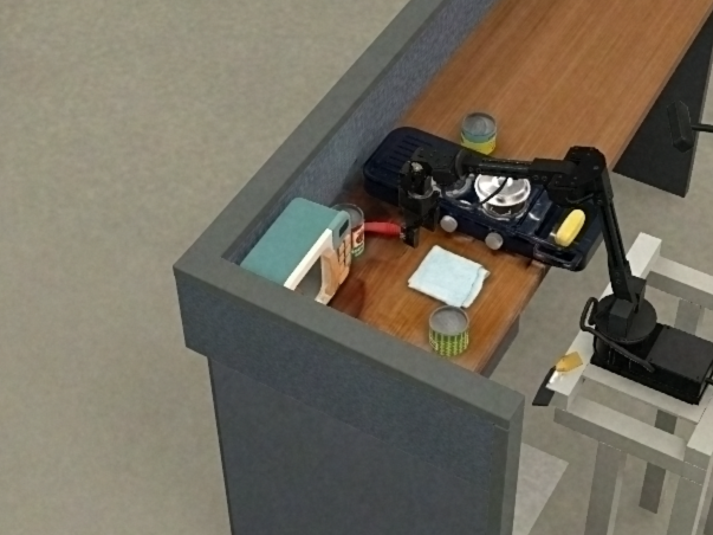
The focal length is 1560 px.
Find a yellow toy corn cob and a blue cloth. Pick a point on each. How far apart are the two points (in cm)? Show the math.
Yellow toy corn cob: at (574, 225), depth: about 267.5 cm
Blue cloth: at (434, 279), depth: about 262.8 cm
Gap across the image: about 25.6 cm
Depth gap = 267.5 - 262.8 = 4.7 cm
Distance = sqrt(gap across the image^2 + depth gap^2) = sqrt(25.6^2 + 4.7^2) = 26.0 cm
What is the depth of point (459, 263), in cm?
265.4
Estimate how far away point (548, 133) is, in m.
2.899
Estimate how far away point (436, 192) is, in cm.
252.9
